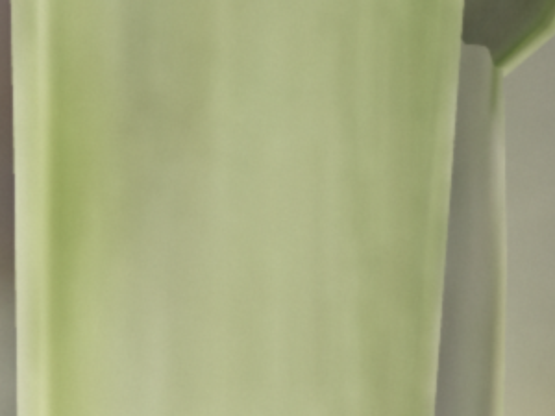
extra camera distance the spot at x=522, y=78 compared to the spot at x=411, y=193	38 mm
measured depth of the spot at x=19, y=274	80 mm
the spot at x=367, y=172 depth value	75 mm
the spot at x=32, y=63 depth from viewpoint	75 mm
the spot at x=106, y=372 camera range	77 mm
